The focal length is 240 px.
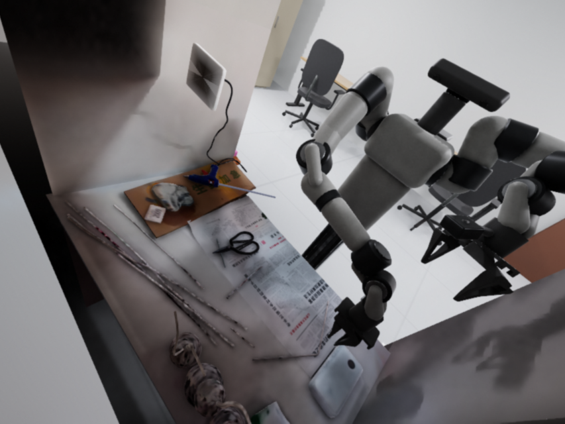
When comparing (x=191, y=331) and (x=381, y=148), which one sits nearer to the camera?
(x=191, y=331)

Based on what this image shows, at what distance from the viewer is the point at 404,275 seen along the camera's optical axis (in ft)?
7.460

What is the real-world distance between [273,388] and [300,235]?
5.010 feet

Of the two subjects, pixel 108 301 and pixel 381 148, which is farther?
pixel 381 148

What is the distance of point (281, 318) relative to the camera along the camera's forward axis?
0.644 meters

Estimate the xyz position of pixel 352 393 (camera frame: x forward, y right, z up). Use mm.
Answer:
(596, 170, -446)

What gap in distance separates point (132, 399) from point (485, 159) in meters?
1.449

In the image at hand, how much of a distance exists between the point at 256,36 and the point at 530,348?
0.896 meters

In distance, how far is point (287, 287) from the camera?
720 millimetres

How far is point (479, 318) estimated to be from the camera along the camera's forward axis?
1.826 feet

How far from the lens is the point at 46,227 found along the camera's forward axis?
1197 millimetres

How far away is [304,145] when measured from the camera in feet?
2.050

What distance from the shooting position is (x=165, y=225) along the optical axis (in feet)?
2.182

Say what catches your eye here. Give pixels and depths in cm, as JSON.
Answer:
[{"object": "grey rag", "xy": [173, 198], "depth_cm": 71.1}, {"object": "woven gourd", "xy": [198, 389], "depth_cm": 39.8}, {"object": "newspaper", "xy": [278, 289], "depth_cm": 70.3}, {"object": "brown cardboard", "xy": [206, 198], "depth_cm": 79.7}, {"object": "white rectangular panel", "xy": [199, 73], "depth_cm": 47.9}, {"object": "white rounded rectangular box", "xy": [344, 371], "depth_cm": 59.7}]

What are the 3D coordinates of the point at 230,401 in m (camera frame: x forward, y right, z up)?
(0.365, -0.081, -0.296)

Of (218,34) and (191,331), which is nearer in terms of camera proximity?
(191,331)

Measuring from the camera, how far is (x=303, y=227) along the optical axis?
2117 millimetres

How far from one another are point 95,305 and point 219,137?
3.269ft
